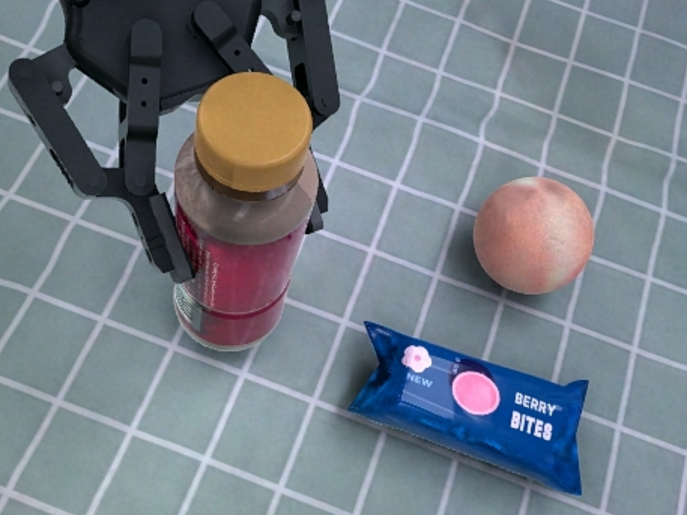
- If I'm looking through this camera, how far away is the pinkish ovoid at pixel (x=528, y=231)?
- 17.5 inches.
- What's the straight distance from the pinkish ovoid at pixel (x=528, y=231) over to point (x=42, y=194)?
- 10.2 inches.
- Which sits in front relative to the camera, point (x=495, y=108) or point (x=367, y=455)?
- Point (x=367, y=455).
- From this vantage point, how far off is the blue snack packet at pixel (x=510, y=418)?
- 16.7 inches.
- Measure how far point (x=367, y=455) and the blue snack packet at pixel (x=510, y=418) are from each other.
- 2.8 inches.
